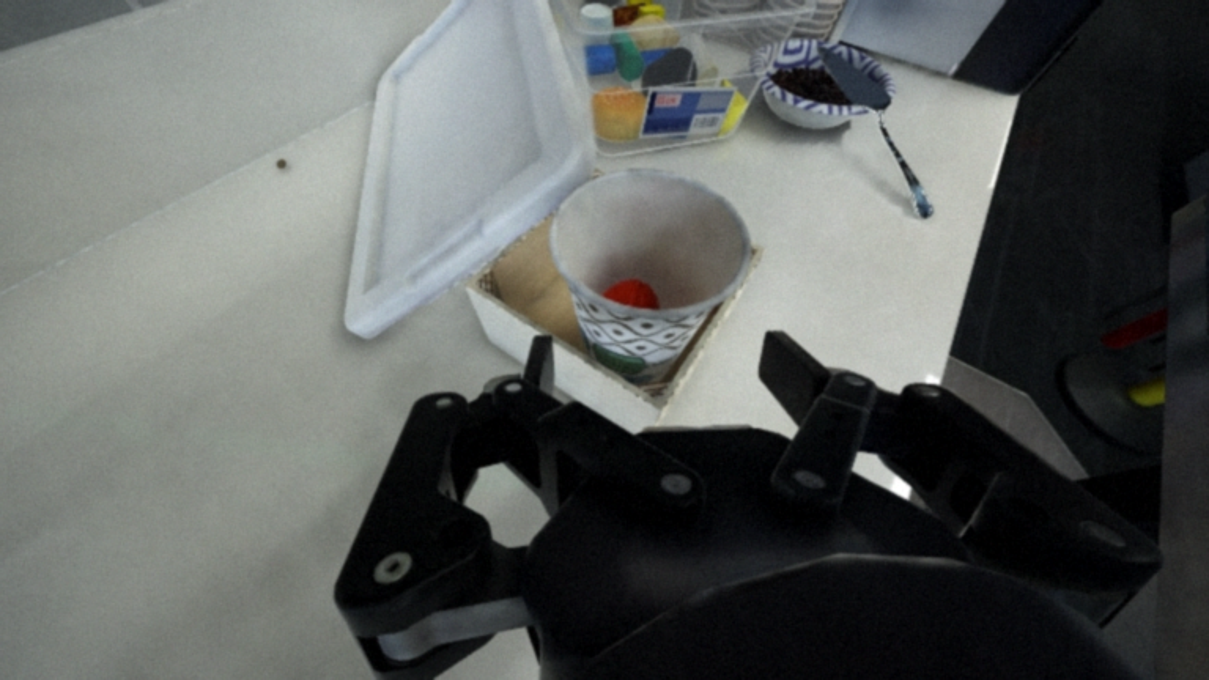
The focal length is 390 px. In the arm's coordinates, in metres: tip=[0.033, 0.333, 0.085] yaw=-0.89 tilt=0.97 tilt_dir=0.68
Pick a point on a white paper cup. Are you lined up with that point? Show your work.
White paper cup: pixel (680, 265)
Spot straight below the gripper: (632, 410)
Error right in the picture ~ 0.028 m
Error up in the picture ~ 0.063 m
Picture right, in the arm's axes = (cos(yaw), sin(yaw)) = (cos(-0.89), sin(-0.89)) = (0.629, -0.777)
Picture up, in the arm's axes = (-sin(yaw), cos(yaw)) = (0.777, 0.629)
Move = error right * picture right + error up * picture up = 0.028 * (0.629, -0.777) + 0.063 * (0.777, 0.629) = (0.067, 0.018) m
Goal = tip + move = (0.033, 0.333) + (0.067, 0.018) = (0.100, 0.351) m
Distance to move = sqrt(0.067**2 + 0.018**2) = 0.069 m
Lined up (within 0.02 m)? 0.069 >= 0.02, so no
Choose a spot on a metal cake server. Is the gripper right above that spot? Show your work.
Metal cake server: pixel (872, 93)
Spot straight below the gripper: (632, 410)
Error right in the picture ~ 0.262 m
Error up in the picture ~ 0.303 m
Picture right, in the arm's axes = (cos(yaw), sin(yaw)) = (cos(-0.89), sin(-0.89)) = (0.629, -0.777)
Picture up, in the arm's axes = (-sin(yaw), cos(yaw)) = (0.777, 0.629)
Move = error right * picture right + error up * picture up = 0.262 * (0.629, -0.777) + 0.303 * (0.777, 0.629) = (0.400, -0.013) m
Goal = tip + move = (0.033, 0.333) + (0.400, -0.013) = (0.433, 0.320) m
Distance to move = sqrt(0.400**2 + (-0.013)**2) = 0.400 m
Lined up (within 0.02 m)? 0.400 >= 0.02, so no
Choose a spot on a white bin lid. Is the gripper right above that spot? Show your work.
White bin lid: pixel (477, 173)
Spot straight below the gripper: (632, 410)
Error right in the picture ~ -0.094 m
Error up in the picture ~ 0.132 m
Picture right, in the arm's axes = (cos(yaw), sin(yaw)) = (cos(-0.89), sin(-0.89)) = (0.629, -0.777)
Picture up, in the arm's axes = (-sin(yaw), cos(yaw)) = (0.777, 0.629)
Move = error right * picture right + error up * picture up = -0.094 * (0.629, -0.777) + 0.132 * (0.777, 0.629) = (0.043, 0.156) m
Goal = tip + move = (0.033, 0.333) + (0.043, 0.156) = (0.076, 0.489) m
Distance to move = sqrt(0.043**2 + 0.156**2) = 0.162 m
Lined up (within 0.02 m)? 0.162 >= 0.02, so no
